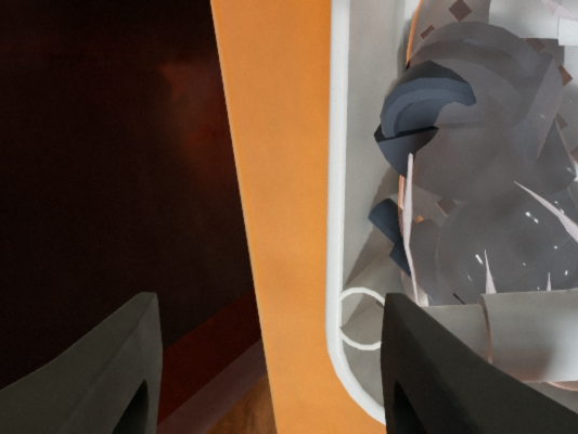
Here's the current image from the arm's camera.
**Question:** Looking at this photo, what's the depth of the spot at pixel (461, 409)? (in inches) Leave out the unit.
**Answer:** 3

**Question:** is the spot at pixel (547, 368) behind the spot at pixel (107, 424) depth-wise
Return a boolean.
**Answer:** true

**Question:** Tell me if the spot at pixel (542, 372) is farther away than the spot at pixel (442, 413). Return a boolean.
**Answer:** true

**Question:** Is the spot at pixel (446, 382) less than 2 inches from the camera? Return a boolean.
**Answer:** false

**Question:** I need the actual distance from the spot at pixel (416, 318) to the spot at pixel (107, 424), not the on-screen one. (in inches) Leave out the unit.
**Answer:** 2

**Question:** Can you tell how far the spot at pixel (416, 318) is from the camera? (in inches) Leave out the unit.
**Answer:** 4

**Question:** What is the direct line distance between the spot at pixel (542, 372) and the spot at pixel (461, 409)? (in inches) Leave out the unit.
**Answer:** 4

